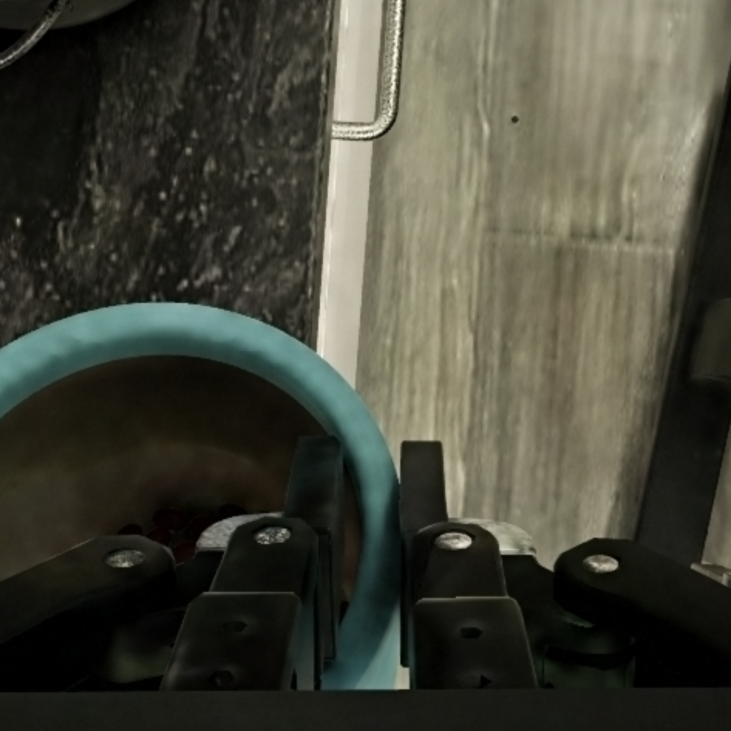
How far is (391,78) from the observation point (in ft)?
1.512

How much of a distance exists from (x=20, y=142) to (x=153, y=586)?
0.773ft

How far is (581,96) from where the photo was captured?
1.194 meters

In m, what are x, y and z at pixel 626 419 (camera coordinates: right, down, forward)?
(0.284, 0.059, 1.196)

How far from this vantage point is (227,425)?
219 millimetres

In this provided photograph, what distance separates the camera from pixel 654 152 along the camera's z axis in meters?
1.193

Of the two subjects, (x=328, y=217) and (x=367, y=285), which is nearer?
(x=328, y=217)

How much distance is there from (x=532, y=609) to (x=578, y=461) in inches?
42.60

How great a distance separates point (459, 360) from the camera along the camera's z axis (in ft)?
3.935

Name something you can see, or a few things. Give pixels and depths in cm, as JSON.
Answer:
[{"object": "red bean", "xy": [175, 520], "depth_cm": 25.0}]

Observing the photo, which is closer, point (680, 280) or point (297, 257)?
point (297, 257)

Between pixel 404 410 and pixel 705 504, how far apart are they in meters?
0.328

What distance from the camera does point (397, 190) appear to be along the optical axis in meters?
1.200

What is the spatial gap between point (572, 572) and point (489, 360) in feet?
3.504

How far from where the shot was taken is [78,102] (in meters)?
0.338

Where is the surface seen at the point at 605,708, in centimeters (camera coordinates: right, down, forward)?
(0.4, 0.6, 2.0)

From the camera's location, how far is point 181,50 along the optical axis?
13.27 inches

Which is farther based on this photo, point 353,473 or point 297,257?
point 297,257
